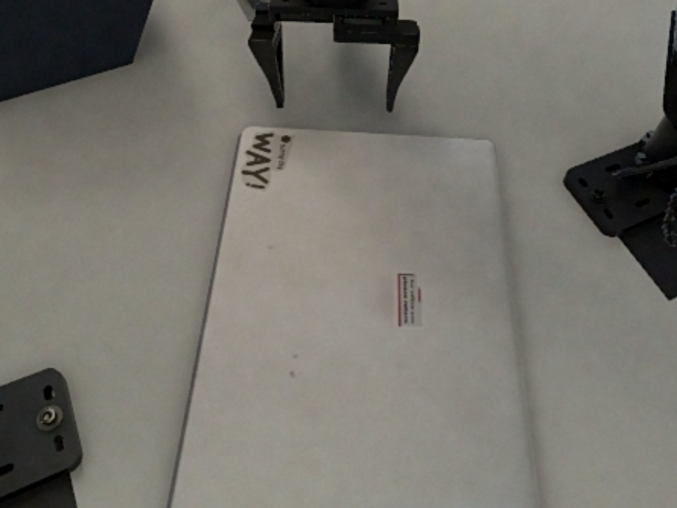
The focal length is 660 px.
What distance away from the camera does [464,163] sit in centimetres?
55.3

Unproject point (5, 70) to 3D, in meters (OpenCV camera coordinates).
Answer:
(-0.284, -0.157, 0.563)

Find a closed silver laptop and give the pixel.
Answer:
[376,303]

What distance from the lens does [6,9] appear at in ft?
1.700

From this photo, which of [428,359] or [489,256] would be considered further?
[489,256]

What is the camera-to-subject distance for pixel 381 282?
0.494m

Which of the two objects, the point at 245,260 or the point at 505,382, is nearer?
the point at 505,382

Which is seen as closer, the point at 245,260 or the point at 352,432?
the point at 352,432

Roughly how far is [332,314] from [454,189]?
151mm

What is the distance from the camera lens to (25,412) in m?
0.444

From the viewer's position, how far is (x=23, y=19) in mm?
531

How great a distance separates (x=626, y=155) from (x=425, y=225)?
204mm

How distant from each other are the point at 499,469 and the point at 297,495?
12.9cm

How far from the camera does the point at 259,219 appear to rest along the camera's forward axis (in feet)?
1.697

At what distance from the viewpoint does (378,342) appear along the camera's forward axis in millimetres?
470

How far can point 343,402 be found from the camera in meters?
0.448

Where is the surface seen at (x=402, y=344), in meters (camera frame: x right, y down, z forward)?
(0.046, 0.063, 0.470)

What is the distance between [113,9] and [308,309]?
1.032ft
